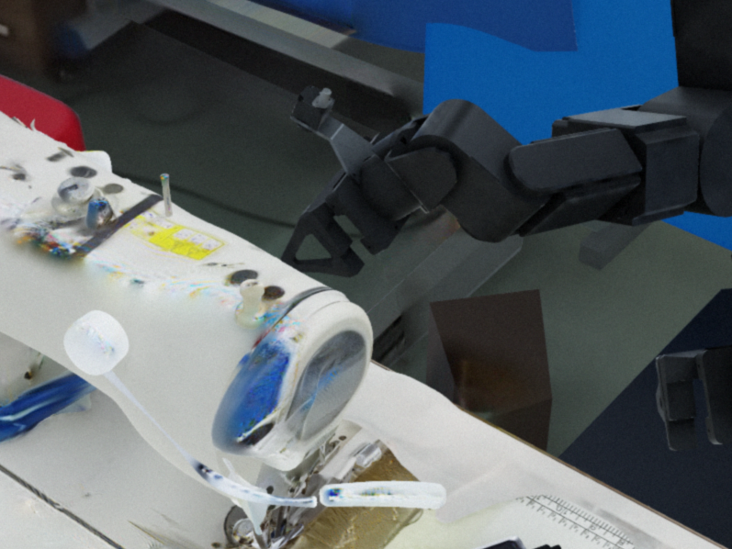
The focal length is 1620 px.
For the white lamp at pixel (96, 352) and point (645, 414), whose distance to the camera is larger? That's point (645, 414).
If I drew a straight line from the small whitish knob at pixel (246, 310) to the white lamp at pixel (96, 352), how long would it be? My estimate is 0.110 meters.
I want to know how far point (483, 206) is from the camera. It's roughly 1.283 meters from the lens.
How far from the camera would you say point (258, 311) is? It's roughly 1.089 meters from the lens.
